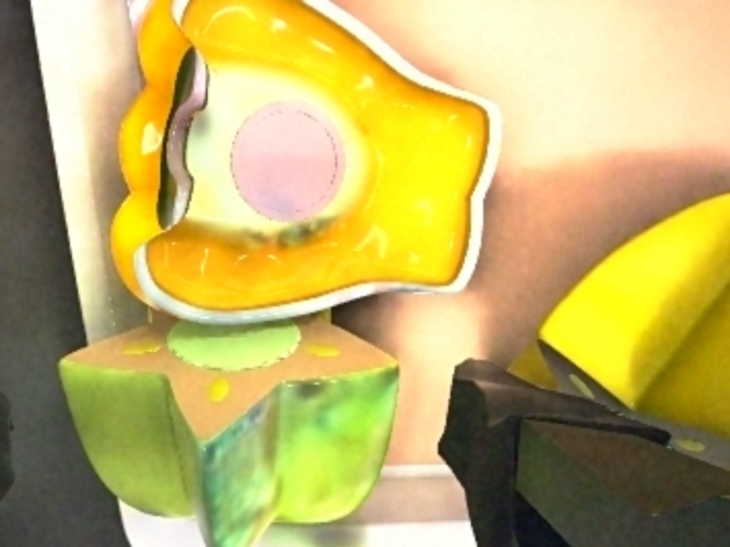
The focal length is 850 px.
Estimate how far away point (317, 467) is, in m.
0.122
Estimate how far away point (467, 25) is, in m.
0.139
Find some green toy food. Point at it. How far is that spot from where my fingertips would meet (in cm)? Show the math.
Where the fingertips would meet: at (233, 415), depth ≈ 12.8 cm
Green toy food: at (299, 385), depth ≈ 11.4 cm
Ahead = object depth - fingertip depth = 11.4 - 12.8 = -1.4 cm
Right of the fingertips ≈ 1.0 cm
Down from the fingertips ≈ -0.5 cm
Total distance = √(ahead² + right² + down²) = √((-1.4)² + 1.0² + (-0.5)²) = 1.8 cm
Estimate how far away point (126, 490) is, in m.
0.129
